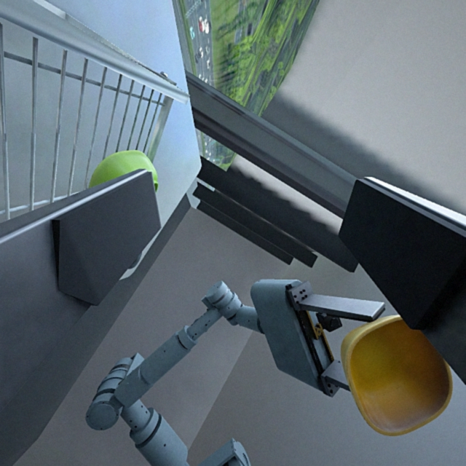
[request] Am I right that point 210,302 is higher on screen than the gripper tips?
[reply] No.
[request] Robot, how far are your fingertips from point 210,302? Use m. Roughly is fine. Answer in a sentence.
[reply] The distance from the fingertips to point 210,302 is 0.39 m.
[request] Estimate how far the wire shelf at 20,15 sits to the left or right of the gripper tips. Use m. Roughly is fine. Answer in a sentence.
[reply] The lateral shift required before the jaws line up with the wire shelf at 20,15 is 0.10 m to the left.
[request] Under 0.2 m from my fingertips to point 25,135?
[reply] No
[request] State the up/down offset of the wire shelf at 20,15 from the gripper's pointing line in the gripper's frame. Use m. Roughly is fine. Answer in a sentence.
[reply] In gripper coordinates, the vertical delta from the gripper's pointing axis to the wire shelf at 20,15 is 0.07 m up.
